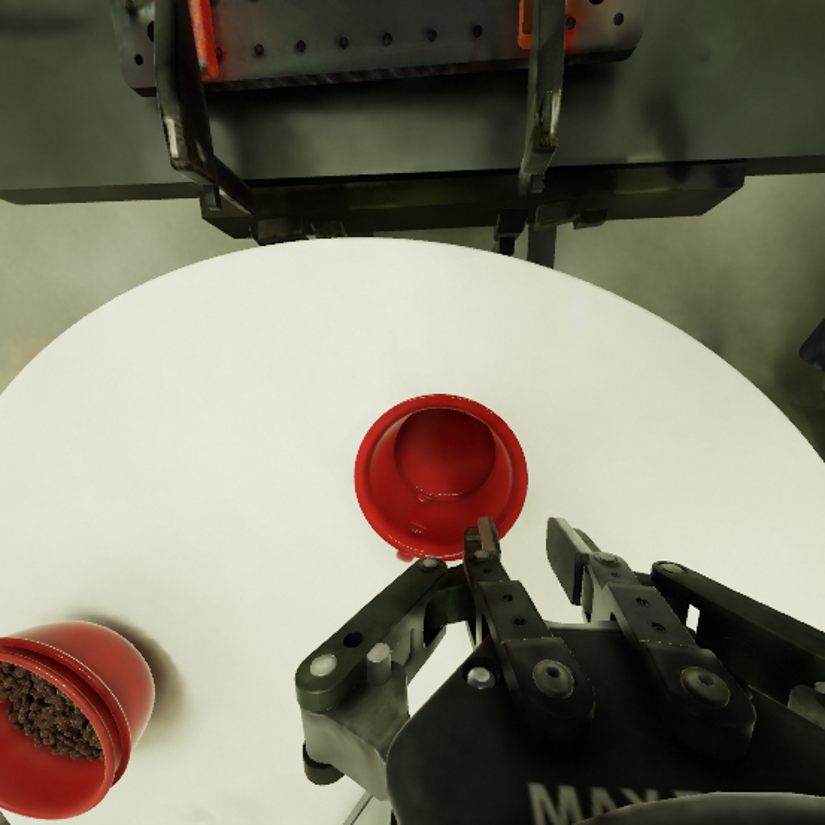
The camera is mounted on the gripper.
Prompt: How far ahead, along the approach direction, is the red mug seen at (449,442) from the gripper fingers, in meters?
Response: 0.095 meters

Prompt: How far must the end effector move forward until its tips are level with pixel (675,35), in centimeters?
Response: 11.5 centimeters

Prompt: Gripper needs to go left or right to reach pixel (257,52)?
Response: left

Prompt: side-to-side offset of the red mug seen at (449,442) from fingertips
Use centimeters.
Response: 3.5 centimeters to the left

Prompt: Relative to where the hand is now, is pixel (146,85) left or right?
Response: left

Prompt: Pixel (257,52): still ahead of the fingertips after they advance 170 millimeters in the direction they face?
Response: nope

